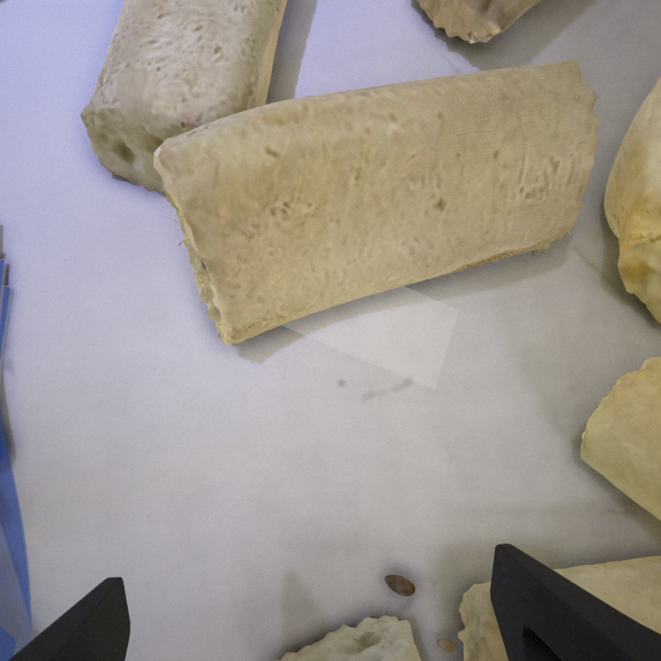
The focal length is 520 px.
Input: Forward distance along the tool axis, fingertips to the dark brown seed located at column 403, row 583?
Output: 0.074 meters
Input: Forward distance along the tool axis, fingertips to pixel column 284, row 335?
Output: 0.127 meters
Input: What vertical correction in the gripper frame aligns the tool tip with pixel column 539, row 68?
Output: 0.111 meters up
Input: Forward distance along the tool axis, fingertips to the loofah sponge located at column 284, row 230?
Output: 0.102 meters
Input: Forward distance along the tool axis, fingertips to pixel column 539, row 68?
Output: 0.107 meters
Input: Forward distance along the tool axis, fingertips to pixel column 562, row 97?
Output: 0.103 meters
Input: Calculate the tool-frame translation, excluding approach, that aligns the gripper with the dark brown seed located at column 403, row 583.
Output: 0.038 meters to the right / 0.076 meters down
